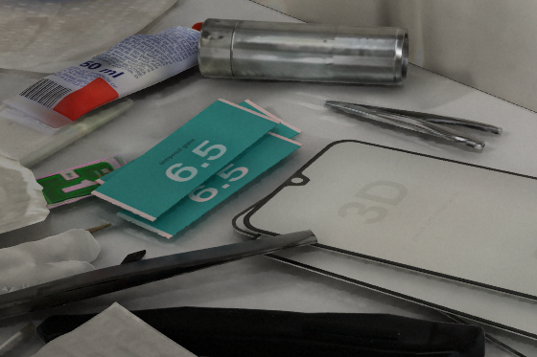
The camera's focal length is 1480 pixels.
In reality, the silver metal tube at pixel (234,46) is 0.023 m wide.
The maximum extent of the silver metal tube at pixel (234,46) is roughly 0.083 m.
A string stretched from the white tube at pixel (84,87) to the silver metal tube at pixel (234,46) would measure 0.061 m.
